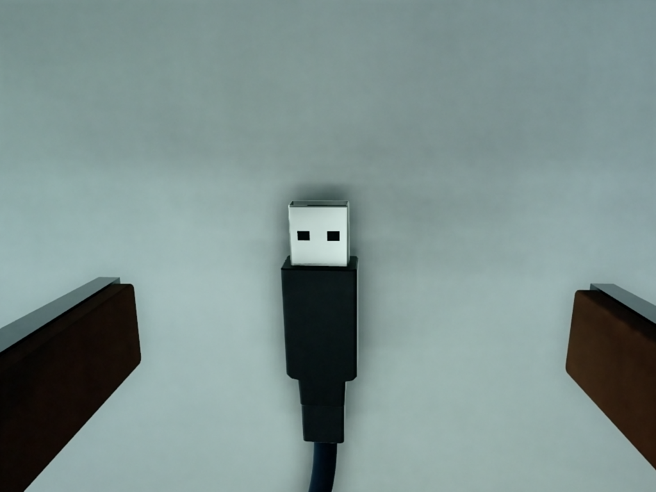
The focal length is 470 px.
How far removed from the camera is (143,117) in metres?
0.10

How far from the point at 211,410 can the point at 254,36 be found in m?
0.09

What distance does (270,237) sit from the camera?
10.3cm

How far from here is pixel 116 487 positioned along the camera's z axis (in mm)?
125

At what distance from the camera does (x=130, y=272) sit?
107 millimetres

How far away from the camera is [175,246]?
0.10 metres

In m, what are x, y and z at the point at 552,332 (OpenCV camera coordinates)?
(0.052, 0.020, 0.107)

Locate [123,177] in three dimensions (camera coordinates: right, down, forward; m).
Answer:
(-0.044, -0.015, 0.101)

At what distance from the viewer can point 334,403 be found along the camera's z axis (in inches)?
4.06

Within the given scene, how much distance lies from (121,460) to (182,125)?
0.09 m

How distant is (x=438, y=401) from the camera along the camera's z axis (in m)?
0.11

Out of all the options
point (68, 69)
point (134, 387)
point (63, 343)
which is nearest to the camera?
point (63, 343)

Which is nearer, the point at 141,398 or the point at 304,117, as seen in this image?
the point at 304,117

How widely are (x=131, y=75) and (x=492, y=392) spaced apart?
0.11m

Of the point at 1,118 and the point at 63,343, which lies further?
the point at 1,118

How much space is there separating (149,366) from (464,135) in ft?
0.30

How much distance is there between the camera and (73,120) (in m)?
0.10

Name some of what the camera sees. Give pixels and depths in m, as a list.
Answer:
- usb plug (308, 323): 0.098 m
